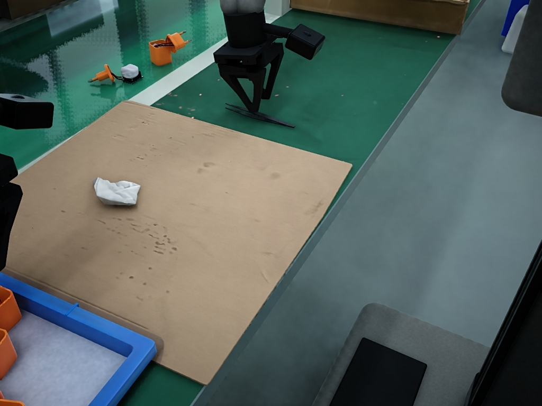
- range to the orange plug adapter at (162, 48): 958mm
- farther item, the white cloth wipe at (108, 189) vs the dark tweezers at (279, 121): the dark tweezers
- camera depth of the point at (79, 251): 595mm
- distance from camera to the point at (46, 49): 1021mm
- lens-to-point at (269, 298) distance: 556mm
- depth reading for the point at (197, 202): 665mm
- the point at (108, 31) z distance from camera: 1093mm
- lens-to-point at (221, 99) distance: 876mm
